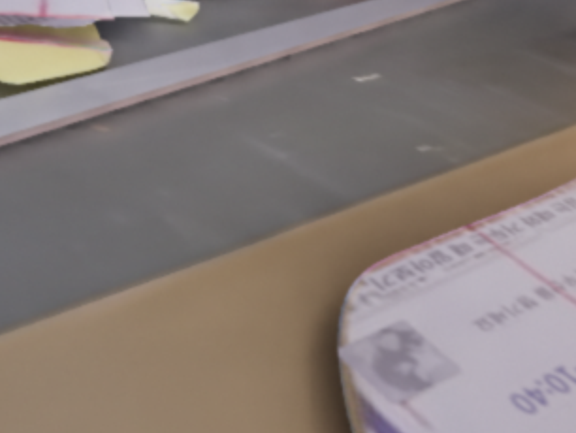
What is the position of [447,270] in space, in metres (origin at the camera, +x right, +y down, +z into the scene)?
(0.038, 0.013, 0.194)

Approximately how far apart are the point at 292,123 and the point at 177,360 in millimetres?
137

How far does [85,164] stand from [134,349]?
8.8cm

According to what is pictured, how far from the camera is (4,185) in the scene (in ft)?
0.735

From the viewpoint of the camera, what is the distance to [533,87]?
353mm

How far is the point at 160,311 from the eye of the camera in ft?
0.599

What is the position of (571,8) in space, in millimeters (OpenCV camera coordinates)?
(162, -119, 480)

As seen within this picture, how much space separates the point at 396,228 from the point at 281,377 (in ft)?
0.248

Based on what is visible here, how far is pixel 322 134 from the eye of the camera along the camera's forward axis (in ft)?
0.927

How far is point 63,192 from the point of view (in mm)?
225

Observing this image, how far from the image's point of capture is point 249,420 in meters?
0.156

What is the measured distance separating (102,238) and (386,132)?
123mm

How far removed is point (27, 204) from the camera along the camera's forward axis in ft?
0.712

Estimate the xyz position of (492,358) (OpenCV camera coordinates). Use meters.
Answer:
(0.043, 0.030, 0.170)

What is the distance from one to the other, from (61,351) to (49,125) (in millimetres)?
108

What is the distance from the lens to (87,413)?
152 mm

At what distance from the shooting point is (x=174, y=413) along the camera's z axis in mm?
155
